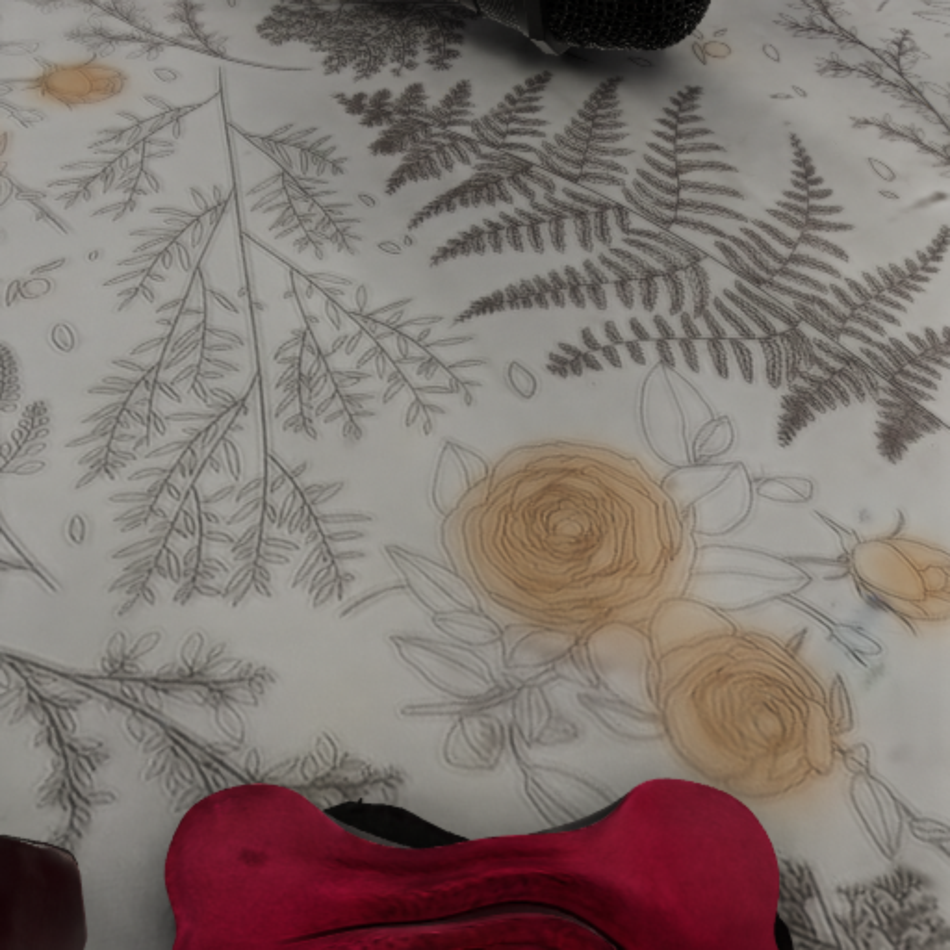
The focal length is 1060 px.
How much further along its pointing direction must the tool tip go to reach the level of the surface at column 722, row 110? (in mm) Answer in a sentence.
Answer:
The gripper's remaining advance to be level with the surface at column 722, row 110 is 185 mm.
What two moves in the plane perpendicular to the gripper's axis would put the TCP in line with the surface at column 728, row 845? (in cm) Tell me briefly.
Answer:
The gripper should go 2.6 cm right and 1.7 cm down.
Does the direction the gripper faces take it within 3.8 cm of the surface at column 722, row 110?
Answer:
No.
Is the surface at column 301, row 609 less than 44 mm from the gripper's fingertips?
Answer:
No.
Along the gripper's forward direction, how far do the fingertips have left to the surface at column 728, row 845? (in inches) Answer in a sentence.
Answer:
In the gripper's forward direction, the gap from the tips to the surface at column 728, row 845 measures 0.6 in.
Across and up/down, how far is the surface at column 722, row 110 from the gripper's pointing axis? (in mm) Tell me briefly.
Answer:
It's 55 mm right and 65 mm up.
